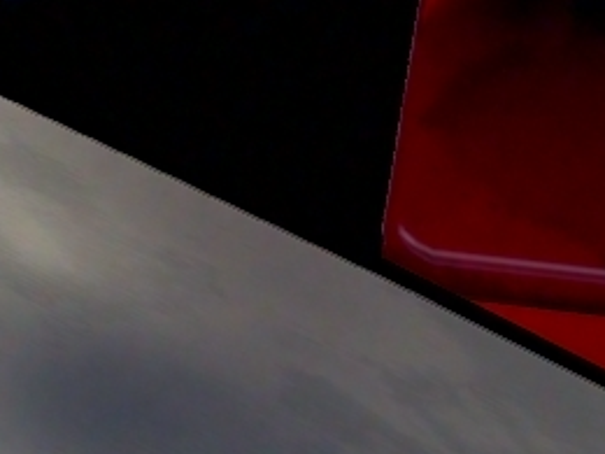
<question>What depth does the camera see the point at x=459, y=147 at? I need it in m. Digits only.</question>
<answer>1.43</answer>
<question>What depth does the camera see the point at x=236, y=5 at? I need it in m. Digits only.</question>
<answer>2.03</answer>
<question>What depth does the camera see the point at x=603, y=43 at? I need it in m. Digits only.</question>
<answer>1.46</answer>
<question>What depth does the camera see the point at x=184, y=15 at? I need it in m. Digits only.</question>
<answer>2.03</answer>
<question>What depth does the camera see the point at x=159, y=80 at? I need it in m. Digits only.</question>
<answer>2.01</answer>
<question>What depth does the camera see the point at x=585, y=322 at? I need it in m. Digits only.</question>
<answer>1.42</answer>
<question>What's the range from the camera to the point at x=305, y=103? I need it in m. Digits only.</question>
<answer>2.00</answer>
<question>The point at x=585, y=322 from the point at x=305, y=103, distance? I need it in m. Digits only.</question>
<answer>0.60</answer>
